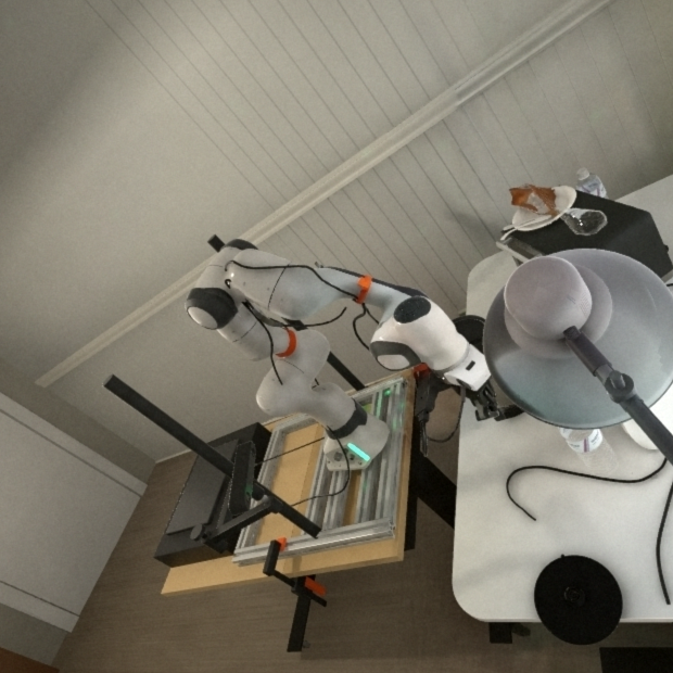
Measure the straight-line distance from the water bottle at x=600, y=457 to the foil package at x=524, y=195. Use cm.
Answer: I get 78.8cm.
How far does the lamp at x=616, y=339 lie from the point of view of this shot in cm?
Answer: Close to 46.6cm.
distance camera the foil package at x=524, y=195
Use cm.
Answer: Looks like 141.3cm.
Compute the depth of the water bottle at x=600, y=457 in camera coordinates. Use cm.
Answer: 94.3cm.
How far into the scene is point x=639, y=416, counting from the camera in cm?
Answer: 37.5cm.
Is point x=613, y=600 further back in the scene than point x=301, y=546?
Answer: No
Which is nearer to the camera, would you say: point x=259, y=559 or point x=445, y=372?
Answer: Point x=445, y=372 is closest.
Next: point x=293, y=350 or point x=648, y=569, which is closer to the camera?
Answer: Should be point x=648, y=569.
